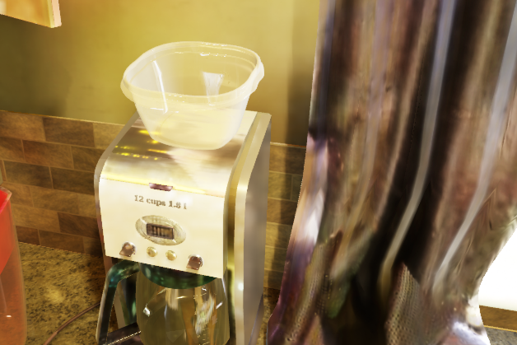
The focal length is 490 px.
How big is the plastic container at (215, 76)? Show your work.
True size ≈ 14.8 cm
Edges: (121, 88), (247, 100)
Size in the image = √((247 − 121)² + (100 − 88)²) = 127 px
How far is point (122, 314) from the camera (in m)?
0.71
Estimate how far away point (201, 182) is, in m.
0.56
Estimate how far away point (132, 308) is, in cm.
71.9
